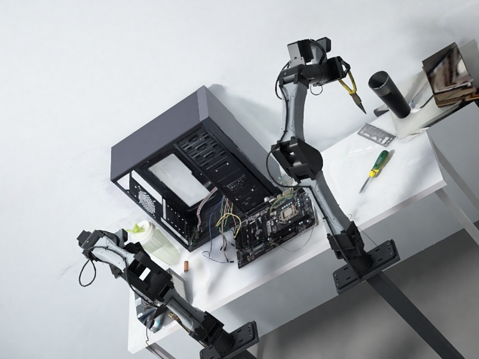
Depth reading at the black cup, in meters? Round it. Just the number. 3.1
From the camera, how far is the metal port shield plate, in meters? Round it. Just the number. 3.2
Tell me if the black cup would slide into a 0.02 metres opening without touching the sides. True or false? False
